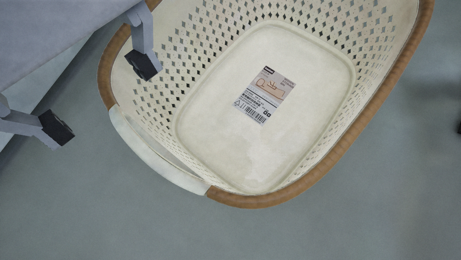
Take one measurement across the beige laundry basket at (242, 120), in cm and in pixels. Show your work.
True size ≈ 22.7 cm
Edges: (104, 104), (382, 104)
Apparent size = 382 − 104 = 278 px
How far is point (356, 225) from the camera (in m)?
0.33
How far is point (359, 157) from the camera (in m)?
0.35
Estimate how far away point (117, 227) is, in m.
0.36
